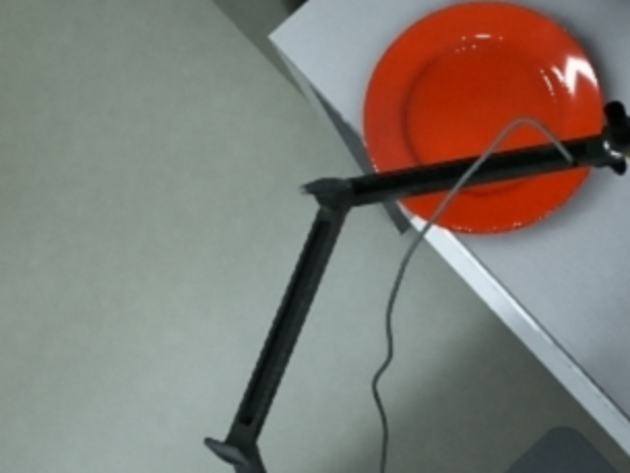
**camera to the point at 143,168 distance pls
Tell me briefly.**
That's 2.53 metres.

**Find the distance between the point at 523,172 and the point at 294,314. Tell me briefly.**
Somewhere around 0.23 metres.

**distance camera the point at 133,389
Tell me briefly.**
Maybe 2.45 metres.

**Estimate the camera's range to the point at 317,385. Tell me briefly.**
Estimated at 2.39 metres.

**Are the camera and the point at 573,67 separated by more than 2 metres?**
No

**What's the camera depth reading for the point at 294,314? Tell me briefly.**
1.14 metres.

